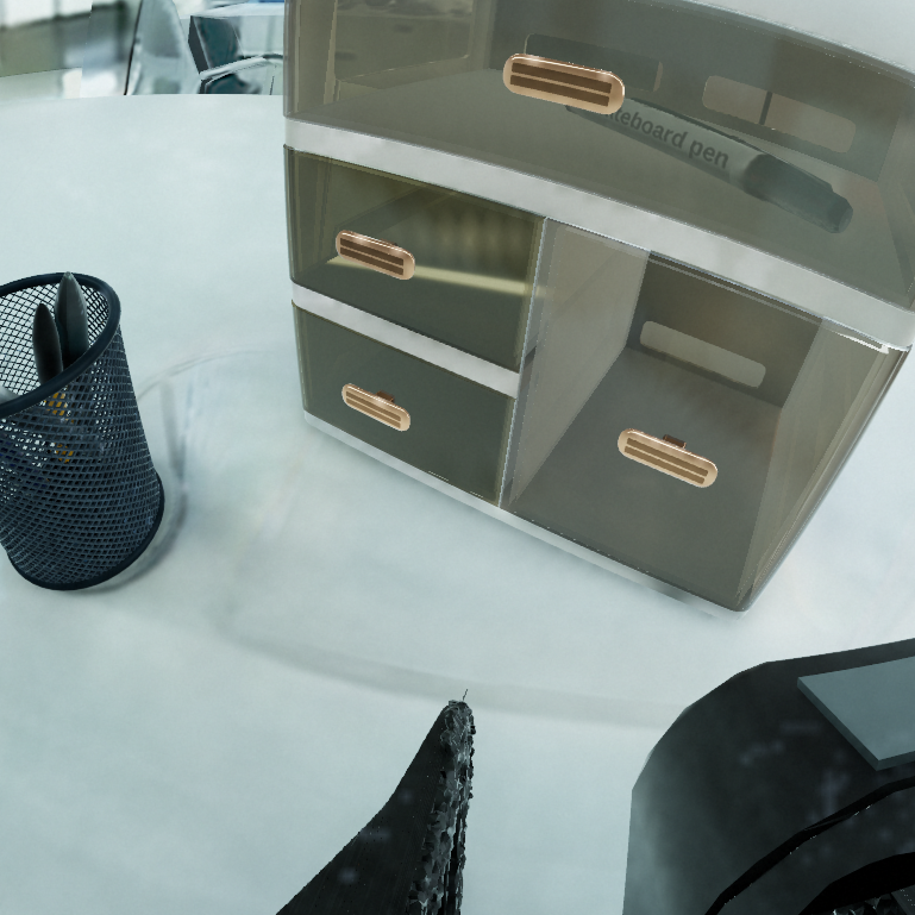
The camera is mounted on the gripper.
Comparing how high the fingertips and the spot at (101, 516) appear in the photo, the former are lower.
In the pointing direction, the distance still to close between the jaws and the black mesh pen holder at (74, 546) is 0.062 metres.
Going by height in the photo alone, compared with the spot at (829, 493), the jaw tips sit lower.
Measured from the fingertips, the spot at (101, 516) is 0.182 metres away.
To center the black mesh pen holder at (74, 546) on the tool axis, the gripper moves 0.179 metres left and 0.016 metres down.
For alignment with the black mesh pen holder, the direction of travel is left.
